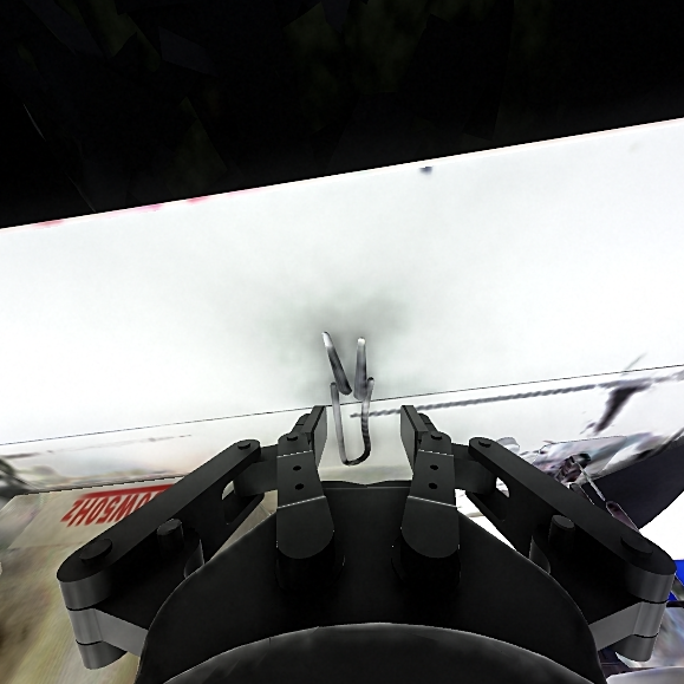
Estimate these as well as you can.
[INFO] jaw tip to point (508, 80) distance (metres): 0.42
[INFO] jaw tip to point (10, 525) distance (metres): 0.29
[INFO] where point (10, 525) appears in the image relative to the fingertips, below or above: below
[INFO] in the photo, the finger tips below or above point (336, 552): above
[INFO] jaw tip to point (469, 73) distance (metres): 0.42
